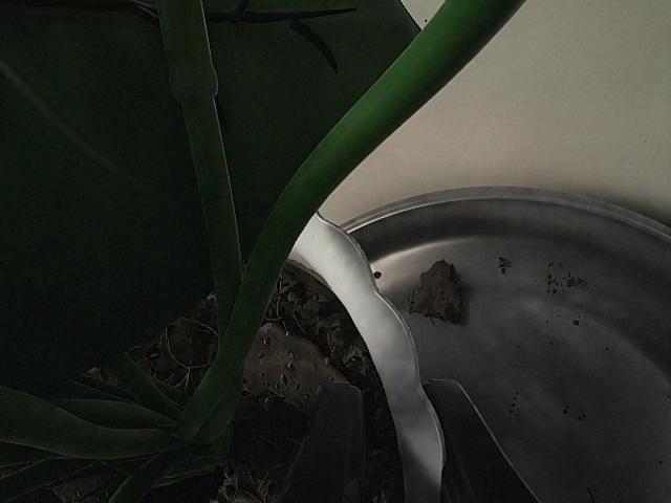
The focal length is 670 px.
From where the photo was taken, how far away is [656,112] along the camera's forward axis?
0.205 m

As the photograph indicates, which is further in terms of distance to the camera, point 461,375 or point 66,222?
point 461,375

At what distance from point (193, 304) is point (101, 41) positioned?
0.032 meters

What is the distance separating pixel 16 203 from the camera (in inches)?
2.55

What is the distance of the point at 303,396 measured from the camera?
0.123 metres

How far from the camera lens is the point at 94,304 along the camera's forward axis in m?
0.072

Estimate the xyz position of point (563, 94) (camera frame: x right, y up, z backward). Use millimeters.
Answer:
(74, 51, -218)

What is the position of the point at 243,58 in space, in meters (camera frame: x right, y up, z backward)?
(-0.012, 0.025, -0.086)

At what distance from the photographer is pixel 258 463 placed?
0.128m

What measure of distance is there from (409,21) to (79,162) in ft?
0.198

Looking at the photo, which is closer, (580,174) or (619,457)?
(619,457)

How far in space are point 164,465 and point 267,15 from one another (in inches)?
2.58

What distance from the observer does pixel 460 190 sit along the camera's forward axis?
0.206 meters

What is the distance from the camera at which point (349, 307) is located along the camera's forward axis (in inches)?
3.87

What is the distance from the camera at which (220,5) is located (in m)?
0.086

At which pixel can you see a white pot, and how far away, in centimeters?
[355, 288], 9.5 centimeters

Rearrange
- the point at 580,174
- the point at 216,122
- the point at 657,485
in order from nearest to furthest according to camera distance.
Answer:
the point at 216,122 < the point at 657,485 < the point at 580,174

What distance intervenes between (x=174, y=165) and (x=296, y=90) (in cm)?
2.4
